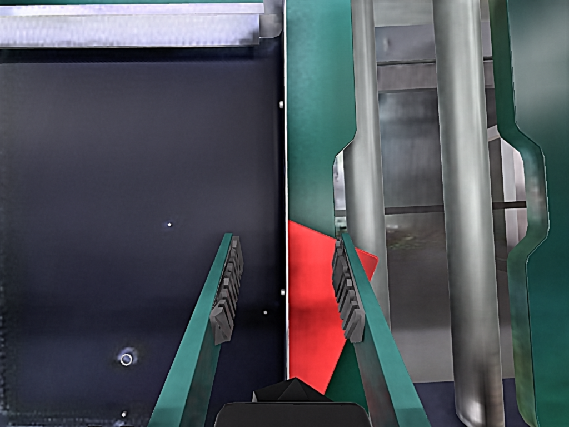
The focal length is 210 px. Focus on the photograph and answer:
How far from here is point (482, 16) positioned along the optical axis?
0.290 m

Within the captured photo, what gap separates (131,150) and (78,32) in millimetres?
90

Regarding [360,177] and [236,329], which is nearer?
[236,329]

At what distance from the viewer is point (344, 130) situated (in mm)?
195

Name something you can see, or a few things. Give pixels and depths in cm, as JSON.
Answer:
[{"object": "steel roller", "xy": [463, 57], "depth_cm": 21.6}]

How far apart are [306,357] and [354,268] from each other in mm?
126

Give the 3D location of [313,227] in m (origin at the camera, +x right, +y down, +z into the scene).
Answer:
(0.027, 0.013, 0.195)

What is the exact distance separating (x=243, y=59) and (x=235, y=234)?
14.6 cm

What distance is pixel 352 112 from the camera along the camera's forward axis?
19.6cm

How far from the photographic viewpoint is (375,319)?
0.252 feet

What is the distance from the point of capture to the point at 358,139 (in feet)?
0.705

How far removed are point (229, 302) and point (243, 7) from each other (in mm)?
230

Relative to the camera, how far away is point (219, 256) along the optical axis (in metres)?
0.100

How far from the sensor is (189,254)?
175 mm

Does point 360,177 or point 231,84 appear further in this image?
point 360,177

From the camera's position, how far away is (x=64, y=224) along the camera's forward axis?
176mm

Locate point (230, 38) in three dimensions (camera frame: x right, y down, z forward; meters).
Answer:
(-0.040, -0.131, 0.158)
